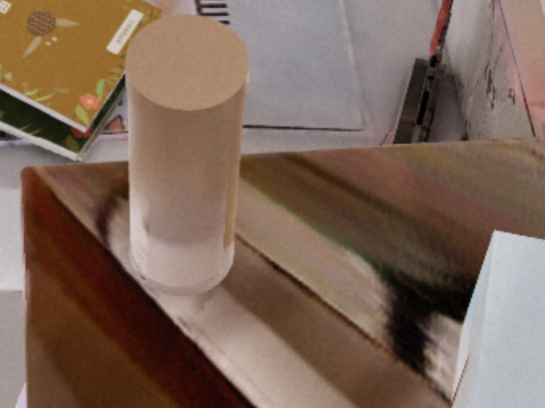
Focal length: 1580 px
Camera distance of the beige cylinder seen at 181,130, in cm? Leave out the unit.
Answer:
92.7
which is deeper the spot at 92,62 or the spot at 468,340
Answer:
spot at 92,62
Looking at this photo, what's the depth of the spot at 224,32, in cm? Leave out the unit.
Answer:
94.4
